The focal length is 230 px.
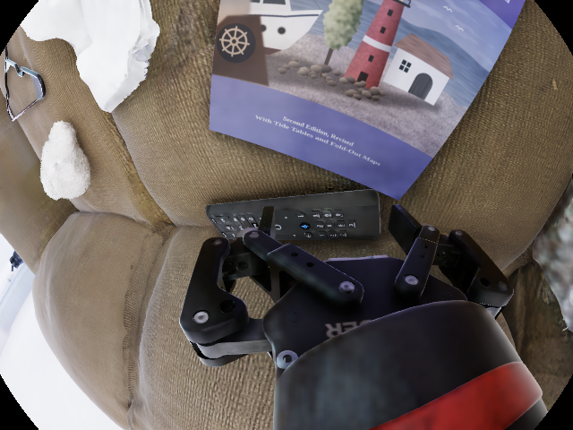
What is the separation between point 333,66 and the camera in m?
0.103

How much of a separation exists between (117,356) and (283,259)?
1.230 feet

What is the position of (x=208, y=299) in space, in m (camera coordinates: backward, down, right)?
(-0.074, 0.030, -0.028)

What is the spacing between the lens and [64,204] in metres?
0.485

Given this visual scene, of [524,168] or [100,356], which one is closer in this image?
[524,168]

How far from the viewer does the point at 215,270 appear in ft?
0.290

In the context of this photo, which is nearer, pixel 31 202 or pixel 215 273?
pixel 215 273

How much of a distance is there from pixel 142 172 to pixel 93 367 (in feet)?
1.154

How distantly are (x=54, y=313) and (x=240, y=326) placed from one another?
1.692 ft

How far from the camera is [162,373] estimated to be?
0.557 feet

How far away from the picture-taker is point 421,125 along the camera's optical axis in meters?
0.112

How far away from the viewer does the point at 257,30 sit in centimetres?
9.5

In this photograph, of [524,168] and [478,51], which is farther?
[524,168]

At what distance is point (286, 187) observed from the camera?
20.9 centimetres

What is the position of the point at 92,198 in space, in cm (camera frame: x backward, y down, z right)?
(-35.1, -3.5, -40.7)

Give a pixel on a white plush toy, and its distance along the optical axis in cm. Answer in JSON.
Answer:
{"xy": [60, 166], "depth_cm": 19.7}

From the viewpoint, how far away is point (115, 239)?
1.074 ft

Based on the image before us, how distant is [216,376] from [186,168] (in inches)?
7.71
